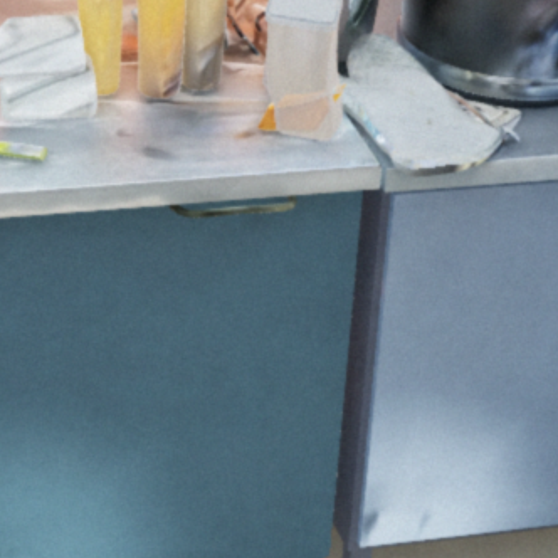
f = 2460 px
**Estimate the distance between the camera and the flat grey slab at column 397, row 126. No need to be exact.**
12 ft

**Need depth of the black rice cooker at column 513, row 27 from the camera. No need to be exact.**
12 ft

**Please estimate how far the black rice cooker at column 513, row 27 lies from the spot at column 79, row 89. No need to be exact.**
2 ft

